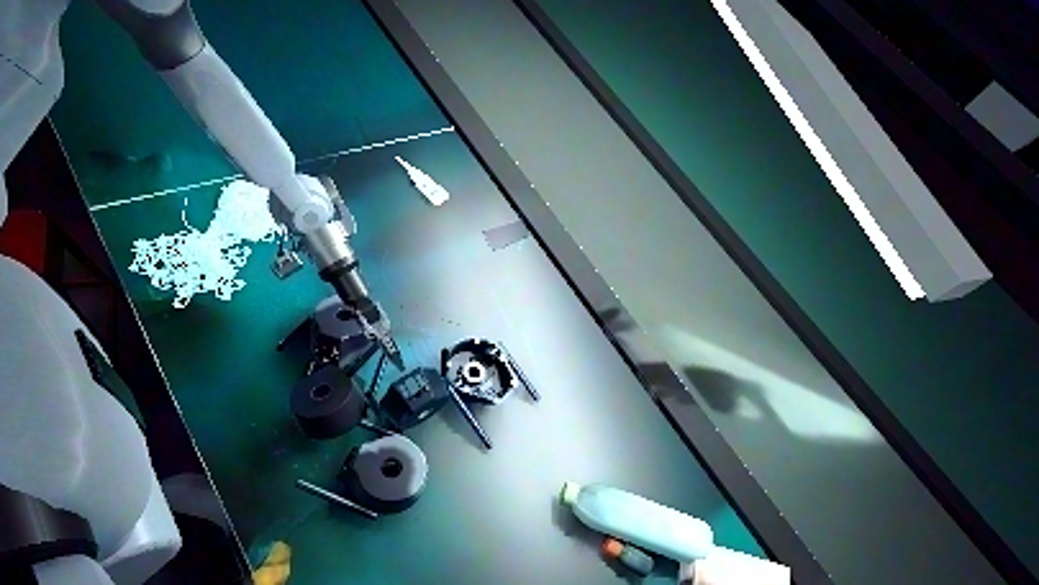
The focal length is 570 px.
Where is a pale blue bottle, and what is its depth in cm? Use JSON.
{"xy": [642, 527], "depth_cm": 99.8}
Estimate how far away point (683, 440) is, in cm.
118.9
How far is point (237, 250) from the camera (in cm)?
112.1
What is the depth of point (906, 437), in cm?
133.4
